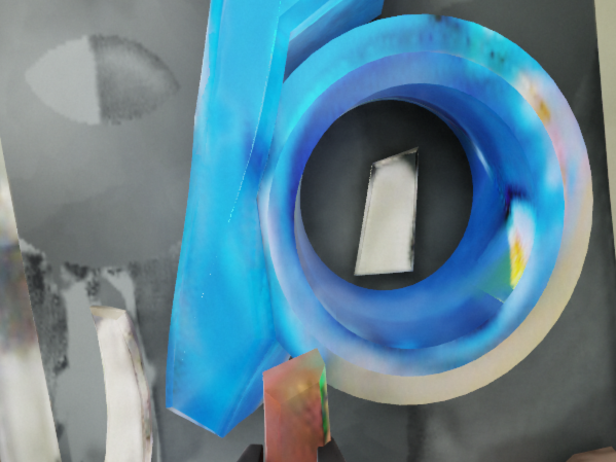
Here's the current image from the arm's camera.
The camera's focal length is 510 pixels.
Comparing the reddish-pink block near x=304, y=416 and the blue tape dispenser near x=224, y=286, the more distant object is the blue tape dispenser.
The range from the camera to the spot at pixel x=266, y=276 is 144 millimeters.
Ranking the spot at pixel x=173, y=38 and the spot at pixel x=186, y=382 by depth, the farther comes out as the spot at pixel x=173, y=38.
